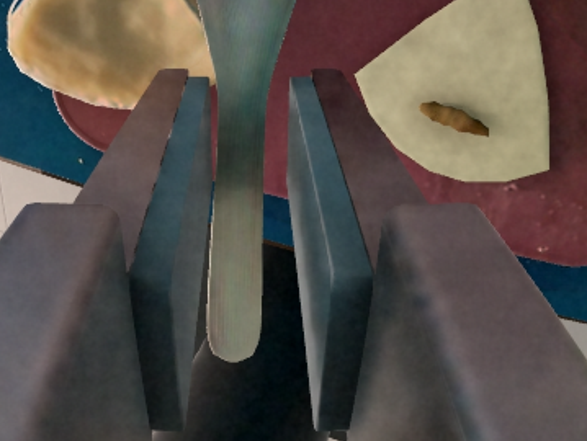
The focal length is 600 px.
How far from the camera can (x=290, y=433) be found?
502 millimetres

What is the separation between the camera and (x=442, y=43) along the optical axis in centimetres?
18.1

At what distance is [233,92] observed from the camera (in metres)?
0.079

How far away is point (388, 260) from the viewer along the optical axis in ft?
0.125

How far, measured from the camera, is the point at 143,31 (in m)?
0.191

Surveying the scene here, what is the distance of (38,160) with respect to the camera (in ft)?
0.875

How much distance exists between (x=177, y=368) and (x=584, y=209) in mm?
194

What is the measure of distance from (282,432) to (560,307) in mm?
322

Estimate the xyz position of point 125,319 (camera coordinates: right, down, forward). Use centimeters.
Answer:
(-1.1, 0.7, 4.0)

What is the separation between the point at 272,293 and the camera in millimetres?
623

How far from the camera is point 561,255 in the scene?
215mm

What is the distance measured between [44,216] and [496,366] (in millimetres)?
28

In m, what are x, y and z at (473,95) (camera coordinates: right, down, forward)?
(0.060, -0.040, 0.188)

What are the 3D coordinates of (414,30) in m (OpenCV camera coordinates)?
(0.039, -0.059, 0.181)

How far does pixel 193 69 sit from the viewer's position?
197 millimetres
